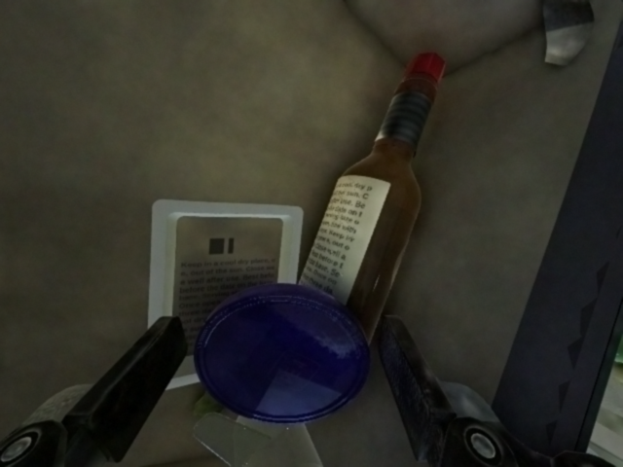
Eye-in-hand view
the spot at (421, 109)-the spot at (299, 336) closer to camera = the spot at (299, 336)
the brown sauce bottle at (372, 251) depth from viewpoint = 104 mm
the spot at (195, 11) camera depth = 100 mm
camera depth of the spot at (270, 30) = 115 mm
the spot at (200, 389) depth estimate = 126 mm
distance between the brown sauce bottle at (372, 251) and the spot at (299, 336) = 53 mm
the spot at (602, 10) distance from viewpoint = 90 mm
3D dist the spot at (195, 11) to the spot at (270, 30) = 36 mm
